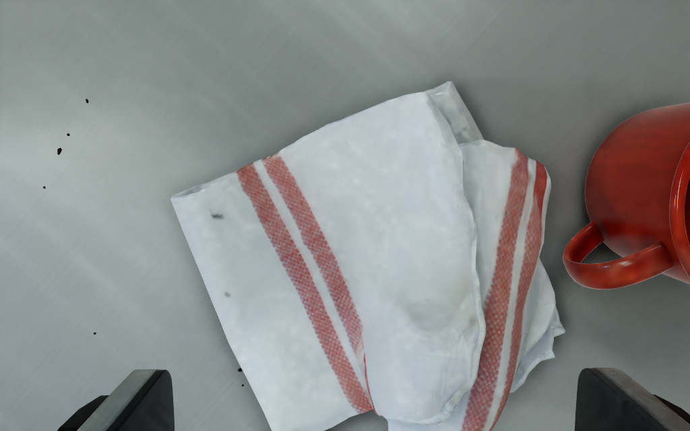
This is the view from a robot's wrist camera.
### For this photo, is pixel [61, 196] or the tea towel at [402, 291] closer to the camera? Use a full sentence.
Of pixel [61, 196] and the tea towel at [402, 291], the lower depth value goes to the tea towel at [402, 291].

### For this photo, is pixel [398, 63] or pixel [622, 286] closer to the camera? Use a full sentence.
Of pixel [398, 63] and pixel [622, 286], the lower depth value goes to pixel [622, 286].

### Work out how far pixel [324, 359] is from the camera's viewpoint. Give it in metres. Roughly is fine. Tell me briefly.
From the lens, pixel [324, 359] is about 0.25 m away.

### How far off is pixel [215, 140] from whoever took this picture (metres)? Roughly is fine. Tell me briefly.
The camera depth at pixel [215, 140] is 0.25 m.

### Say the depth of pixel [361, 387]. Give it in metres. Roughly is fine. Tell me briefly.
The distance between the lens and pixel [361, 387] is 0.25 m.

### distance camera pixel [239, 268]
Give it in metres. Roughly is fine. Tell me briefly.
From the lens, pixel [239, 268] is about 0.23 m away.

